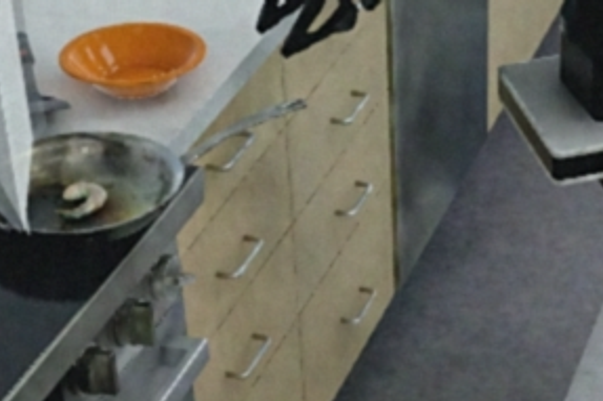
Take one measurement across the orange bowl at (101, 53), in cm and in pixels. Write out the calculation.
True span ≈ 16.8 cm
Opposite edges: (59, 60), (203, 60)
Apparent span = 203 - 59 = 144 px
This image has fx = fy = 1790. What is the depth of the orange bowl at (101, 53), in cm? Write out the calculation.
Distance = focal length · true span / apparent span = 1790 · 16.8 / 144 = 208.8 cm
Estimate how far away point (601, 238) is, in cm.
344.5
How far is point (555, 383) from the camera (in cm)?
304.9
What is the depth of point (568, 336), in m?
3.165
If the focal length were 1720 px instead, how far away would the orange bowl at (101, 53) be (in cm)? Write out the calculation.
Distance = focal length · true span / apparent span = 1720 · 16.8 / 144 = 200.7 cm
